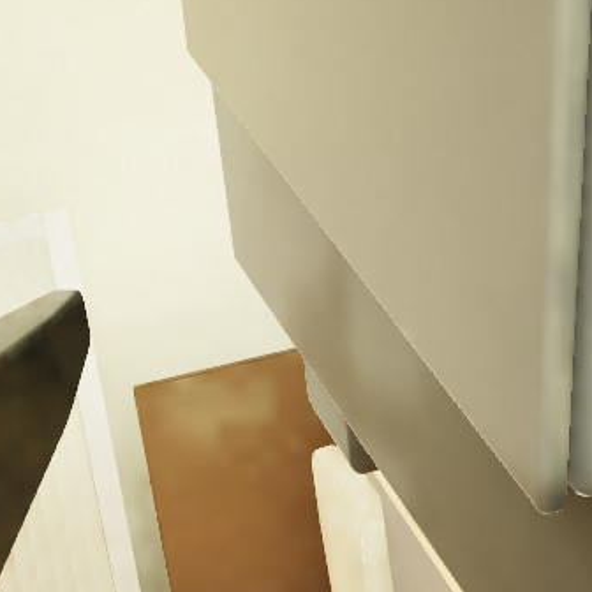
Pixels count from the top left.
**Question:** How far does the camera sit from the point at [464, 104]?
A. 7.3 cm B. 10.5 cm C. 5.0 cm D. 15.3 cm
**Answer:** D

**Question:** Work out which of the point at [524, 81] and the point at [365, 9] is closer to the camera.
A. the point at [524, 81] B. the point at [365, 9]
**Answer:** A

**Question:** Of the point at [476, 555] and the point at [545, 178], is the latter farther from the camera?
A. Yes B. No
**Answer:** B

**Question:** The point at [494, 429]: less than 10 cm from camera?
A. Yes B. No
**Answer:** B

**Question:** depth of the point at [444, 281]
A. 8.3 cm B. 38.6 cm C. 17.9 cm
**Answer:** C

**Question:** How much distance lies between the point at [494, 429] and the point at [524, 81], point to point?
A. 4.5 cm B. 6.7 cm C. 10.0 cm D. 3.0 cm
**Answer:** B

